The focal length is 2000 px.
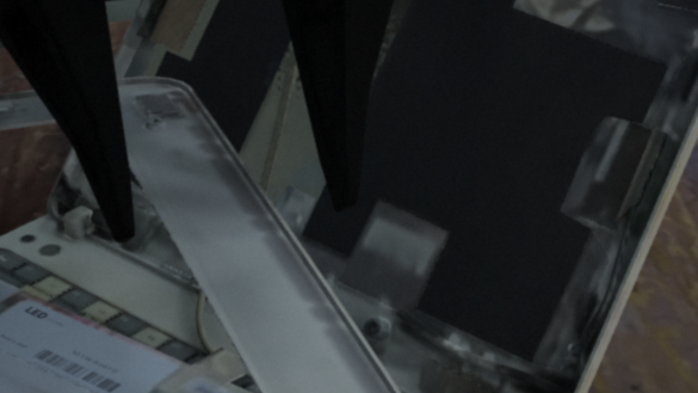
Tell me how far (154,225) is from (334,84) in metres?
0.255

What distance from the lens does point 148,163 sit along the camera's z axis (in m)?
0.591

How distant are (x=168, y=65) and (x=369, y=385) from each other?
35.6 cm

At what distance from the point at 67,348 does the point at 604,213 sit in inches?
7.95

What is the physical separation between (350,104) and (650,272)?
0.326 m

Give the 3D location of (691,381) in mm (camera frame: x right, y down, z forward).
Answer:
(131, 71, 769)

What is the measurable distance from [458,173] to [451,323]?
0.055 m

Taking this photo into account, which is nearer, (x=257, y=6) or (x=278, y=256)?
(x=278, y=256)

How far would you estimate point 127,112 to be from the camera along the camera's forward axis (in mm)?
621

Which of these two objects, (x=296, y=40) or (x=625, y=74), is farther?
(x=625, y=74)

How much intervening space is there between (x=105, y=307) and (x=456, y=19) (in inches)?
6.80

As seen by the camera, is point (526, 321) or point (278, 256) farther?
point (526, 321)

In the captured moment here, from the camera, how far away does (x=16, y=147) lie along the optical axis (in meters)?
0.946

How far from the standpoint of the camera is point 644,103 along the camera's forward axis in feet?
2.273

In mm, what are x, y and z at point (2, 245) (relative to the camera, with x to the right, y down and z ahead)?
(-140, 20, 809)

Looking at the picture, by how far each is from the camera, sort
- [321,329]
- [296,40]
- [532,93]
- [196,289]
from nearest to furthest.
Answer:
1. [321,329]
2. [296,40]
3. [532,93]
4. [196,289]

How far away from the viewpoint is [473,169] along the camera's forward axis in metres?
0.724

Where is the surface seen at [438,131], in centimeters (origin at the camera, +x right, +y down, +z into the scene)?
(3.3, -2.4, 73.7)

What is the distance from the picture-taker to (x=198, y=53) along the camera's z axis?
0.812 m

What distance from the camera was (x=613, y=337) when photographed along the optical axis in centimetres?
79.8

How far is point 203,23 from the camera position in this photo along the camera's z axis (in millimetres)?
816

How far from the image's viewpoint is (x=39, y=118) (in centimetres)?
61.7

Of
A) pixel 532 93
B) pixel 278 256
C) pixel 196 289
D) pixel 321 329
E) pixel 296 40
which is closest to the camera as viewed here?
pixel 321 329
